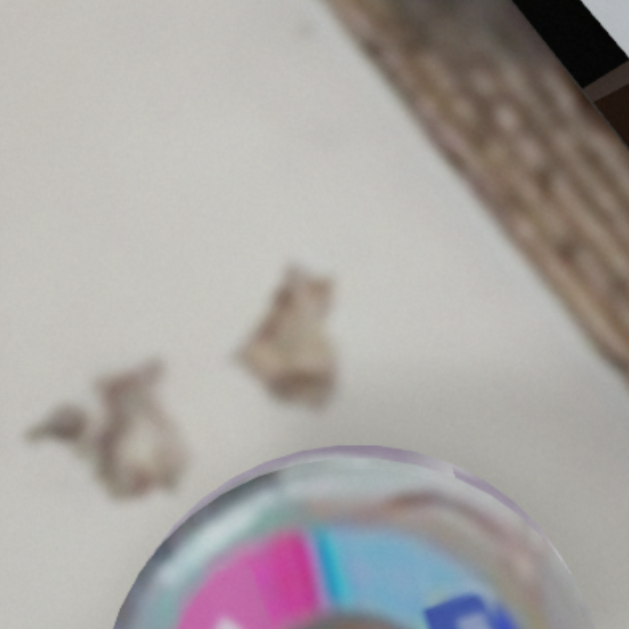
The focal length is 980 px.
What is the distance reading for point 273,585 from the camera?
0.371 ft

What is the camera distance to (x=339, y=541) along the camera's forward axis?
112 mm

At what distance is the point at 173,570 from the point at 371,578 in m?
0.022

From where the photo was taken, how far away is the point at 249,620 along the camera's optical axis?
114 mm

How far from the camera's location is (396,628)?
113 millimetres

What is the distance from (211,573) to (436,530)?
2.6 centimetres

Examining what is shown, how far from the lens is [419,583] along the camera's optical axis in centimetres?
11.2

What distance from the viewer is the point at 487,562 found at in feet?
0.366

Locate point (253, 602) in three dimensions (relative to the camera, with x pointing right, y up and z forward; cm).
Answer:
(-0.7, -3.3, 11.3)

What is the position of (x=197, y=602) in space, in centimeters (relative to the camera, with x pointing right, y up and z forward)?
(-1.3, -3.3, 11.4)

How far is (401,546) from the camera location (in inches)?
4.41

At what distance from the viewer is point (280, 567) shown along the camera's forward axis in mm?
113

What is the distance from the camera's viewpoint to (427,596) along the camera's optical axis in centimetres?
11.2

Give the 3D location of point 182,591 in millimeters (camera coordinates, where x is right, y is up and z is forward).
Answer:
(-15, -31, 114)

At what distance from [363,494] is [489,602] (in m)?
0.019

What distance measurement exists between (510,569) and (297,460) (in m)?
0.027
